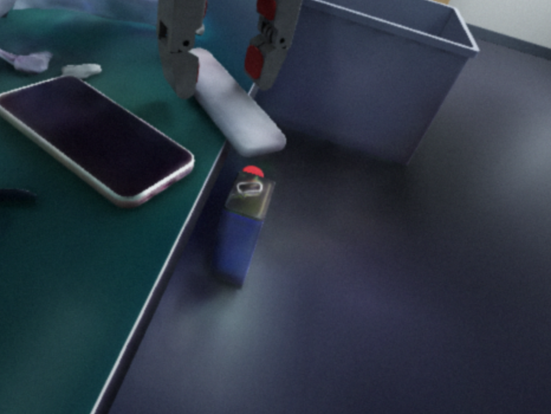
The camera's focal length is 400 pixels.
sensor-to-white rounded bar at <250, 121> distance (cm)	39
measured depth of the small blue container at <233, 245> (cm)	107
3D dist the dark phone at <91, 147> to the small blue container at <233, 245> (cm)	78
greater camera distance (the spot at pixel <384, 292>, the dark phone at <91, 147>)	spot at pixel <384, 292>
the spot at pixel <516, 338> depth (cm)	130
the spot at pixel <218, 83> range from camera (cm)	42
